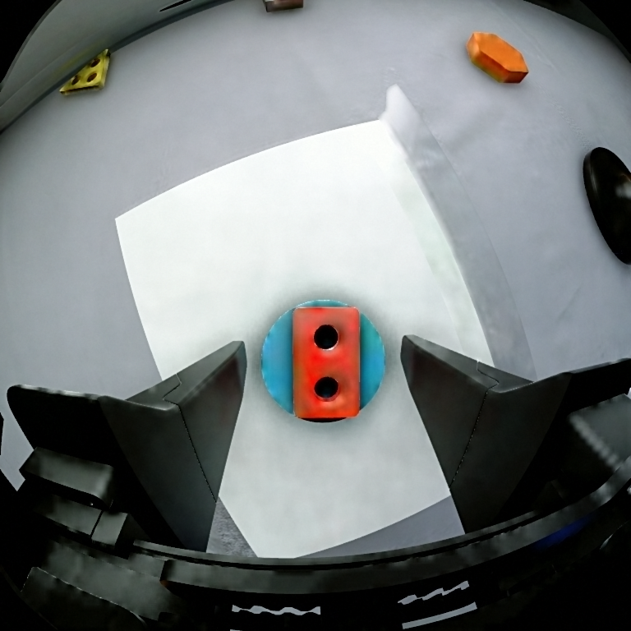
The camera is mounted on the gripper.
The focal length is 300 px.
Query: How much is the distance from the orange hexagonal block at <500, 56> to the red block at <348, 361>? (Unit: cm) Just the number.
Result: 24.3
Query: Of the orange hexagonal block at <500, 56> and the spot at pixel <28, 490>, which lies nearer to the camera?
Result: spot at pixel <28, 490>
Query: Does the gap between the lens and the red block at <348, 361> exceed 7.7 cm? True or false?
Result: True
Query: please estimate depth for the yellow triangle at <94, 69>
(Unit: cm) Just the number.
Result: 13.4
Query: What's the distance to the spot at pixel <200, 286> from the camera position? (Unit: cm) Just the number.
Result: 13.7
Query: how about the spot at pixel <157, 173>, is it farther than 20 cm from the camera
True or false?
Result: False
